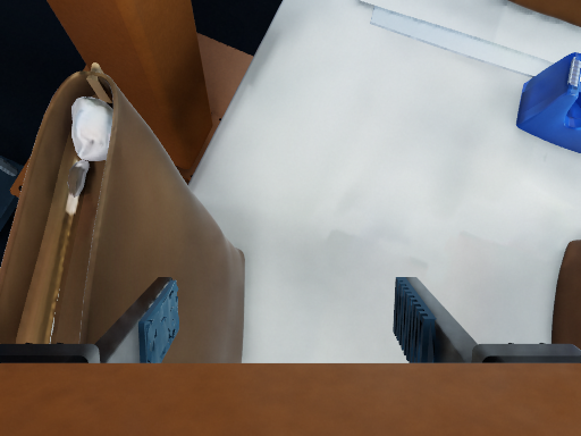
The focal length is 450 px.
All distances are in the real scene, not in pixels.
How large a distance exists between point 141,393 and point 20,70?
158.8cm

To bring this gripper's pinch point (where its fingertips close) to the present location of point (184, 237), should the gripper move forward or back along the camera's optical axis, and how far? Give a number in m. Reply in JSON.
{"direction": "forward", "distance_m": 0.119}

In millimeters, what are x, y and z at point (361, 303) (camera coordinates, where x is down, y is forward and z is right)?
(99, 524, 82)

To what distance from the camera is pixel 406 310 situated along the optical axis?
16.6cm

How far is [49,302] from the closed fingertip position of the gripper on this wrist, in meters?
0.133

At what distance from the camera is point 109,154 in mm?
233

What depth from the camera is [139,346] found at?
144 mm

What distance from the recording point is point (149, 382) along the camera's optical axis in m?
0.092

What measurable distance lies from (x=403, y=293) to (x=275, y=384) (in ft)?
0.308

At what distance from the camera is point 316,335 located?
51.1cm

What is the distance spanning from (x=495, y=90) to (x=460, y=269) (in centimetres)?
25.2

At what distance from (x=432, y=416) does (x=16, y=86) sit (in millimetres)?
1600

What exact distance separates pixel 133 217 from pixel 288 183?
1.034ft

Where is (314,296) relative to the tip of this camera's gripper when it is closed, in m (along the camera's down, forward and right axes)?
(0.055, 0.335, 0.029)

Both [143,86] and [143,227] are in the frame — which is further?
[143,86]

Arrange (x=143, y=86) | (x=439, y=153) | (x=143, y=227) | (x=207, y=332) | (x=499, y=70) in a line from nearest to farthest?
(x=143, y=227)
(x=207, y=332)
(x=439, y=153)
(x=499, y=70)
(x=143, y=86)

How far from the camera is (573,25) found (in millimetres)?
634

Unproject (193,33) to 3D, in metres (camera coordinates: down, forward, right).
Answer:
(-0.300, 0.735, -0.158)

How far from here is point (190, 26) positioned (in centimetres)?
71.0

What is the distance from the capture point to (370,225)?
21.52 inches

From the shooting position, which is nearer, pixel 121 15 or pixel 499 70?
pixel 121 15

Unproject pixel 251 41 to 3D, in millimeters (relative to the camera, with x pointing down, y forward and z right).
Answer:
(-576, 1472, -128)

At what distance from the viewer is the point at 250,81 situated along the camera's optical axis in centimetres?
57.7

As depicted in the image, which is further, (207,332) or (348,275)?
(348,275)

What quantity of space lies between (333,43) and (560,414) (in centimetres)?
58.4

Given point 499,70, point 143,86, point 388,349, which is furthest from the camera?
point 143,86

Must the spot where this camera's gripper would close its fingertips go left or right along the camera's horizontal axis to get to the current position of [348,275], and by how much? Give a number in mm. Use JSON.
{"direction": "right", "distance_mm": 70}
